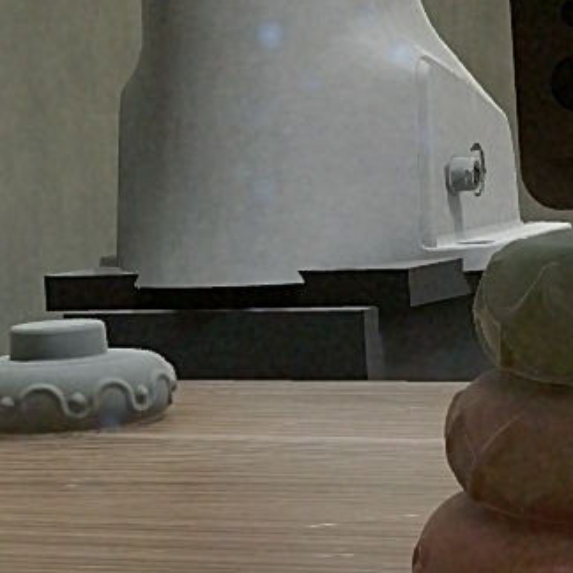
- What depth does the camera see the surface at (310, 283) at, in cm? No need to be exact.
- Depth: 109 centimetres.
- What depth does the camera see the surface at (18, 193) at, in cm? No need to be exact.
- Depth: 185 centimetres.
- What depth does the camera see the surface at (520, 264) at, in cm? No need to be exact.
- Depth: 34 centimetres.
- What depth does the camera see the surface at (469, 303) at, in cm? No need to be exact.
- Depth: 114 centimetres.
